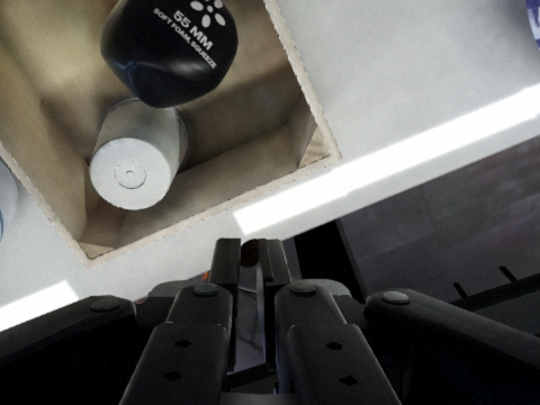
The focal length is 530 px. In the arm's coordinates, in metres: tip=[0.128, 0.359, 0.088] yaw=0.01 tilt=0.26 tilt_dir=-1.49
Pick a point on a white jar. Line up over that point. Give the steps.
White jar: pixel (126, 155)
Spot straight below the gripper: (243, 116)
Gap right in the picture ≈ -0.053 m
Gap up in the picture ≈ -0.002 m
Picture right, in the arm's axes = (cos(yaw), sin(yaw)) = (cos(0.01), sin(0.01)) = (1.000, 0.010)
Picture up, in the arm's axes = (-sin(yaw), cos(yaw)) = (-0.010, 1.000)
Move = gap right × picture right + gap up × picture up = -0.053 × (1.000, 0.010) + (-0.002) × (-0.010, 1.000) = (-0.053, -0.003) m
New position = tip + move = (0.128, 0.359) + (-0.053, -0.003) = (0.075, 0.356) m
Distance to move = √((-0.053)² + (-0.003)²) = 0.053 m
Lined up already (within 0.02 m)? 0.053 ≥ 0.02, so no
